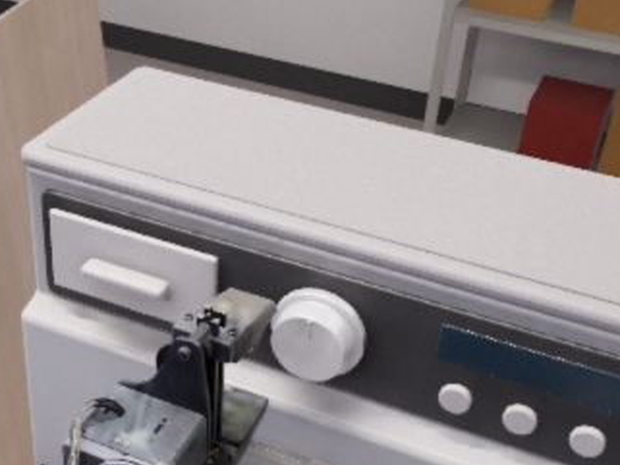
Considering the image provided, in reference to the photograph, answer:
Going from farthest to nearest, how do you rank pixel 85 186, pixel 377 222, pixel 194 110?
pixel 194 110 → pixel 85 186 → pixel 377 222

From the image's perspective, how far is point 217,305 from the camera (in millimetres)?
442

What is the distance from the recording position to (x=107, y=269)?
0.54 meters

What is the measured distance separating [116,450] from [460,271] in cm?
18.0

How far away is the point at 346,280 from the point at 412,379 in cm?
6.2

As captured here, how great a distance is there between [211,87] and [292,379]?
19.2cm

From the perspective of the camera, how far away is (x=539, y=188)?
0.55 metres

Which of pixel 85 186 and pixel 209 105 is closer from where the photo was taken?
pixel 85 186

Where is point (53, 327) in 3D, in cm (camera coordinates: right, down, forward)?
(-14.8, 5.4, 57.3)

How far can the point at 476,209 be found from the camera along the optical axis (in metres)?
0.52

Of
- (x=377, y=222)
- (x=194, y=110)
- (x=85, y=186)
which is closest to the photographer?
(x=377, y=222)

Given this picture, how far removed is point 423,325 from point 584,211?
0.11 metres

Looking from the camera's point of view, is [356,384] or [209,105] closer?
[356,384]

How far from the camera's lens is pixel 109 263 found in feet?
1.79

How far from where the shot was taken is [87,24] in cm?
164.2

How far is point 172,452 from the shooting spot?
402 millimetres

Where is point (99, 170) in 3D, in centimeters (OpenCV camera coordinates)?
(-11.1, -3.3, 52.8)

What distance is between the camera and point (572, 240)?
0.51m

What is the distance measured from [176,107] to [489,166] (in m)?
0.18

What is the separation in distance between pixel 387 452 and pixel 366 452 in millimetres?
12

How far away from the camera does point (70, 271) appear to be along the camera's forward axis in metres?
0.56

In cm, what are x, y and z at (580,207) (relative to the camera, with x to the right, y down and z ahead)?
(13.7, -1.2, 53.4)
